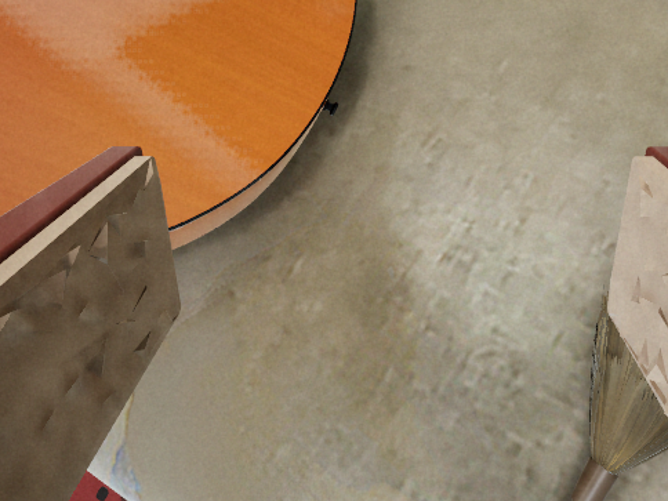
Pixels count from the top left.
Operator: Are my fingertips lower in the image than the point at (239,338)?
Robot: No
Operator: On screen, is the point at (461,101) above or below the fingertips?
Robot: Above
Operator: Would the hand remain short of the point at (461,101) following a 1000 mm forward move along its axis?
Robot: No
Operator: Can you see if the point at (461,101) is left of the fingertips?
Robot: No
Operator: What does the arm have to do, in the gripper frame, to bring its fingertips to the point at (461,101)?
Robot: Right by 58 mm, down by 95 mm, forward by 424 mm
